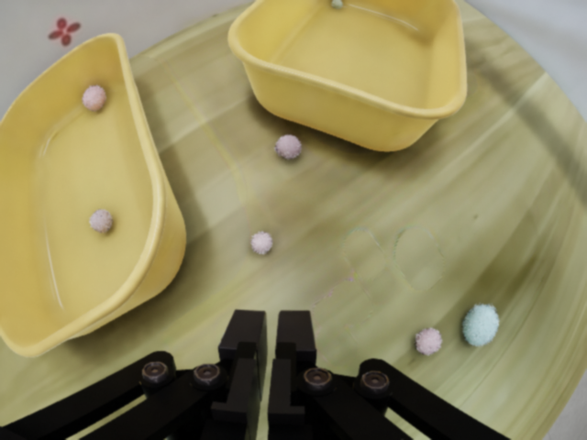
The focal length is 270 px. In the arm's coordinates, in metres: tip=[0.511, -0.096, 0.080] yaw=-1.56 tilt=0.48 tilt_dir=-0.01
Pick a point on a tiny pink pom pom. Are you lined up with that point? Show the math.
Tiny pink pom pom: at (266, 240)
Spot straight below the gripper: (283, 311)
Gap right in the picture ~ -0.010 m
Gap up in the picture ~ 0.043 m
Picture right, in the arm's axes = (cos(yaw), sin(yaw)) = (cos(-1.56), sin(-1.56)) = (0.011, -1.000)
Picture up, in the arm's axes = (-sin(yaw), cos(yaw)) = (1.000, 0.011)
Move = gap right * picture right + gap up * picture up = -0.010 * (0.011, -1.000) + 0.043 * (1.000, 0.011) = (0.043, 0.010) m
New position = tip + move = (0.511, -0.096) + (0.043, 0.010) = (0.554, -0.086) m
Distance to move = sqrt(0.043**2 + 0.010**2) = 0.044 m
Lined up (within 0.02 m)? 0.044 >= 0.02, so no
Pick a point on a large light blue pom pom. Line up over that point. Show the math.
Large light blue pom pom: at (481, 330)
Spot straight below the gripper: (283, 311)
Gap right in the picture ~ 0.126 m
Gap up in the picture ~ -0.022 m
Picture right, in the arm's axes = (cos(yaw), sin(yaw)) = (cos(-1.56), sin(-1.56)) = (0.011, -1.000)
Picture up, in the arm's axes = (-sin(yaw), cos(yaw)) = (1.000, 0.011)
Move = gap right * picture right + gap up * picture up = 0.126 * (0.011, -1.000) + (-0.022) * (1.000, 0.011) = (-0.021, -0.126) m
New position = tip + move = (0.511, -0.096) + (-0.021, -0.126) = (0.490, -0.222) m
Distance to move = sqrt((-0.021)**2 + (-0.126)**2) = 0.128 m
Lined up already (within 0.02 m)? 0.128 >= 0.02, so no
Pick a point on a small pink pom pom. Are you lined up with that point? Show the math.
Small pink pom pom: at (104, 219)
Spot straight below the gripper: (283, 311)
Gap right in the picture ~ -0.129 m
Gap up in the picture ~ 0.055 m
Picture right, in the arm's axes = (cos(yaw), sin(yaw)) = (cos(-1.56), sin(-1.56)) = (0.011, -1.000)
Picture up, in the arm's axes = (-sin(yaw), cos(yaw)) = (1.000, 0.011)
Move = gap right * picture right + gap up * picture up = -0.129 * (0.011, -1.000) + 0.055 * (1.000, 0.011) = (0.054, 0.130) m
New position = tip + move = (0.511, -0.096) + (0.054, 0.130) = (0.565, 0.034) m
Distance to move = sqrt(0.054**2 + 0.130**2) = 0.141 m
Lined up (within 0.02 m)? 0.141 >= 0.02, so no
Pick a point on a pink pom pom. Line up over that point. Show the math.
Pink pom pom: at (96, 99)
Spot straight below the gripper: (283, 311)
Gap right in the picture ~ -0.185 m
Gap up in the picture ~ 0.177 m
Picture right, in the arm's axes = (cos(yaw), sin(yaw)) = (cos(-1.56), sin(-1.56)) = (0.011, -1.000)
Picture up, in the arm's axes = (-sin(yaw), cos(yaw)) = (1.000, 0.011)
Move = gap right * picture right + gap up * picture up = -0.185 * (0.011, -1.000) + 0.177 * (1.000, 0.011) = (0.175, 0.187) m
New position = tip + move = (0.511, -0.096) + (0.175, 0.187) = (0.686, 0.091) m
Distance to move = sqrt(0.175**2 + 0.187**2) = 0.256 m
Lined up already (within 0.02 m)? 0.256 >= 0.02, so no
